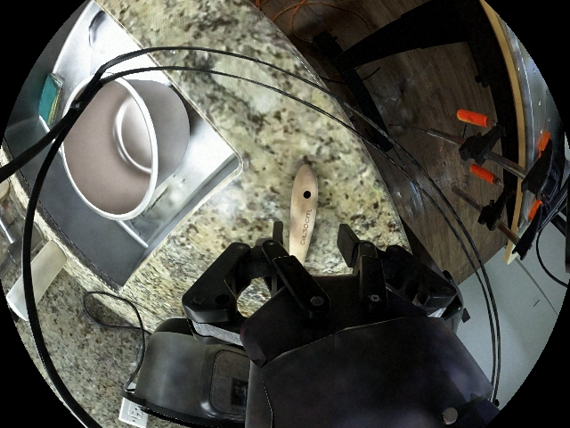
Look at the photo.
Check whether the surface at (135, 201) lies at a greater depth than the wooden spatula near (299, 209). (yes/no) yes
Say the depth of the surface at (482, 147). In millimeters, please. Digits only. 180
Find the depth of the surface at (365, 157). In millimeters, please. Digits only. 165
Relative to the surface at (203, 314), how far back does the surface at (365, 97) sit? In millimeters, please. Digits only. 700
Tell me the distance from the camera to the surface at (286, 99). In millimeters, please. Digits only. 138
